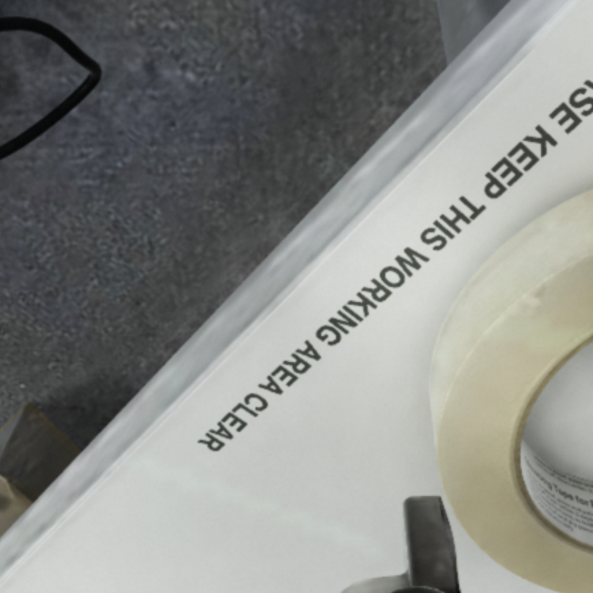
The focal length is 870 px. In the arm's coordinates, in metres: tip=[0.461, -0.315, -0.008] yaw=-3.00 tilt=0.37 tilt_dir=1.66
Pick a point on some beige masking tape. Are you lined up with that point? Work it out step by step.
Beige masking tape: at (582, 239)
Going straight down, the gripper lands at: (516, 418)
Gap right in the image: about 0.012 m
Gap up in the image: about 0.042 m
Image right, in the arm's axes = (cos(yaw), sin(yaw)) = (cos(-3.00), sin(-3.00)) = (-0.990, -0.141)
Image up, in the arm's axes = (-sin(yaw), cos(yaw)) = (0.141, -0.990)
Move = gap right * image right + gap up * image up = 0.012 * (-0.990, -0.141) + 0.042 * (0.141, -0.990) = (-0.006, -0.043) m
Target = tip + move = (0.461, -0.315) + (-0.006, -0.043) = (0.455, -0.358) m
Distance to move = sqrt((-0.006)^2 + (-0.043)^2) = 0.043 m
Lined up (within 0.02 m)? 0.043 >= 0.02, so no
